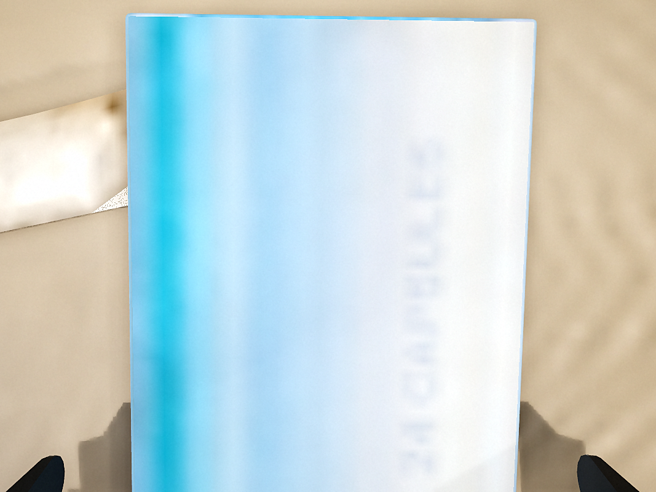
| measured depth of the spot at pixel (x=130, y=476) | 5.0 inches |
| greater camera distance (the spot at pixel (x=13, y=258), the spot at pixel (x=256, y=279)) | the spot at pixel (x=13, y=258) |
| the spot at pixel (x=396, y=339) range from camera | 4.0 inches |
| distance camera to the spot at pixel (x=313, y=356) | 3.9 inches |
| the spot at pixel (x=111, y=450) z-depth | 5.0 inches |
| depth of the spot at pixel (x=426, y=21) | 3.8 inches |
